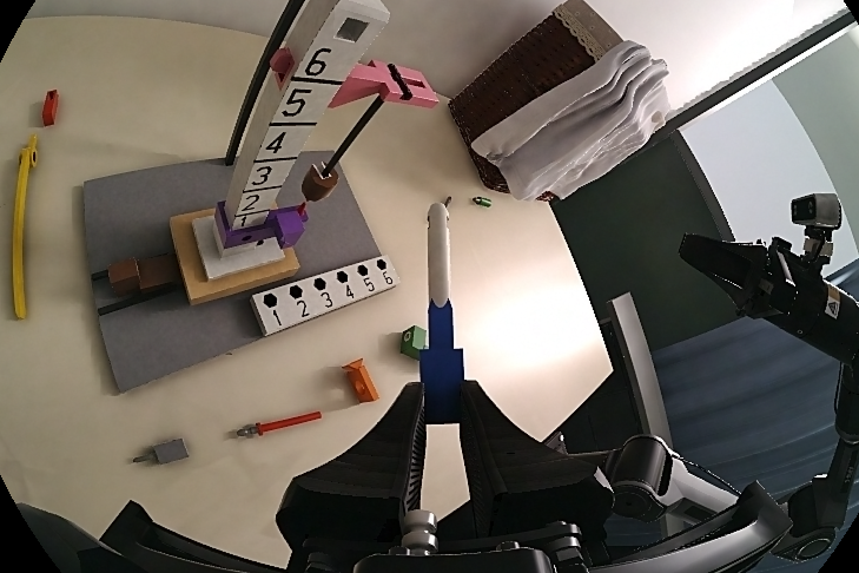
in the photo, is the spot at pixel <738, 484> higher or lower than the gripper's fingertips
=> lower
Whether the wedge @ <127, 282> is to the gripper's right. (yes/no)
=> no
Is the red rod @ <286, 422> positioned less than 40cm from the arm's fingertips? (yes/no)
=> yes
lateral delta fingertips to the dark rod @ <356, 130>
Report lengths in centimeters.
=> left 4.9cm
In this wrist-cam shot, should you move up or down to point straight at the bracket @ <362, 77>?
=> up
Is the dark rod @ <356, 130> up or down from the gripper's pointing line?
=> up
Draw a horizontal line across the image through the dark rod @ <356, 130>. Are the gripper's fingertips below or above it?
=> below
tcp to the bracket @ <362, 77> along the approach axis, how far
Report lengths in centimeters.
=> 5.3cm
